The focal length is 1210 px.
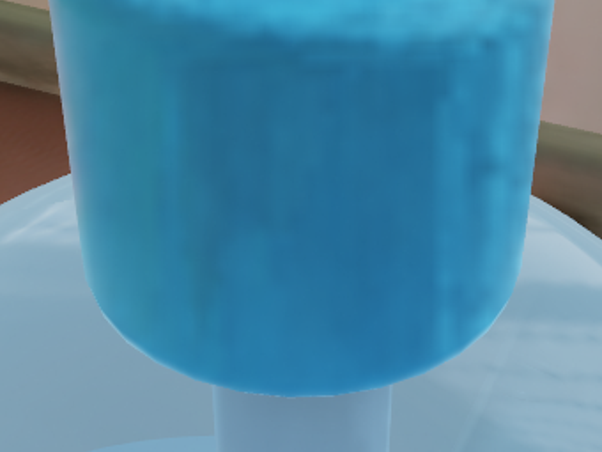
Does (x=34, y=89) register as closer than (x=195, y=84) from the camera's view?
No

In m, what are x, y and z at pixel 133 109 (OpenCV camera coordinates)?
(-0.010, -0.007, 0.075)

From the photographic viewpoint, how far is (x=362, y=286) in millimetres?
79

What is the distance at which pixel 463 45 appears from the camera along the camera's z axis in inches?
2.81

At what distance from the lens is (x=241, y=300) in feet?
0.26

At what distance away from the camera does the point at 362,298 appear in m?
0.08

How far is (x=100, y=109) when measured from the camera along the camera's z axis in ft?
0.25

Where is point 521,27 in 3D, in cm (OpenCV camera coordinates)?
(1.4, -1.2, 7.5)

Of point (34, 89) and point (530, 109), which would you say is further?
point (34, 89)

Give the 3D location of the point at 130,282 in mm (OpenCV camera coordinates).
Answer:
(-12, 4, 84)

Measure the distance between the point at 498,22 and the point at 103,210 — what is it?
0.03 m

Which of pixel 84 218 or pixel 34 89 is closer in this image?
pixel 84 218

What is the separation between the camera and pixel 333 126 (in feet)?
0.23

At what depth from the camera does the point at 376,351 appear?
0.271ft

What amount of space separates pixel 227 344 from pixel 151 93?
19mm

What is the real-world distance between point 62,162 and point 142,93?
39.8 cm

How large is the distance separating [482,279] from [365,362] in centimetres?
1.0

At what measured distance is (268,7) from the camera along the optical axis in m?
0.07

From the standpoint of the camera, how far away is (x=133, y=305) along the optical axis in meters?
0.09

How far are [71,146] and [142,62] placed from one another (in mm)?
15
